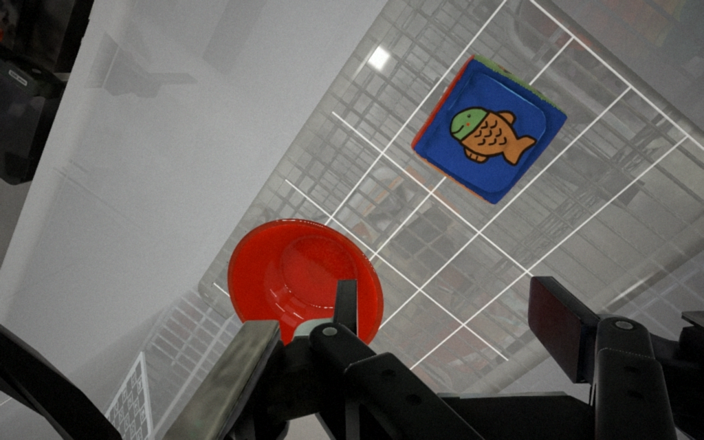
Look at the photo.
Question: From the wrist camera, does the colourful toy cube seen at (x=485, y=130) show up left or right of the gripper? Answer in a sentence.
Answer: The colourful toy cube seen at (x=485, y=130) is positioned to the gripper's right.

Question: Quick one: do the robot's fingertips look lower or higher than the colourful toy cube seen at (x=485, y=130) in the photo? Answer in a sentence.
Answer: In the photo, the robot's fingertips appear lower than the colourful toy cube seen at (x=485, y=130).

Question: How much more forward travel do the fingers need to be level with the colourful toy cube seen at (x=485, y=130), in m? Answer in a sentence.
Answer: Moving straight along its axis, the tool tip reaches the level of the colourful toy cube seen at (x=485, y=130) after 0.14m.

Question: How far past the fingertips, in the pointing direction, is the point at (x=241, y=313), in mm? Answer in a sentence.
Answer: Only counting the approach direction, the point at (x=241, y=313) is forward of the fingertip plane by 236mm.

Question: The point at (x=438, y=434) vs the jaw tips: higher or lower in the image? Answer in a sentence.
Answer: The point at (x=438, y=434) is lower in the image.

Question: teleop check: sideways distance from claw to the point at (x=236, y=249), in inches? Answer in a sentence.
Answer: The side-to-side move that centers the gripper on the point at (x=236, y=249) is 6in to the left.

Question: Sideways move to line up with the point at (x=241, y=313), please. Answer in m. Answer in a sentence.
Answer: Lining my fingers up with the point at (x=241, y=313) takes a sideways move of 0.15m to the left.

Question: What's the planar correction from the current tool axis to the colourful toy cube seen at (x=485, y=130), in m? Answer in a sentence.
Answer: The sideways and vertical offset from the gripper's axis to the colourful toy cube seen at (x=485, y=130) is 0.05m to the right and 0.06m up.

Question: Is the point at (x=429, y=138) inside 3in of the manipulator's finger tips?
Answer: Nope.

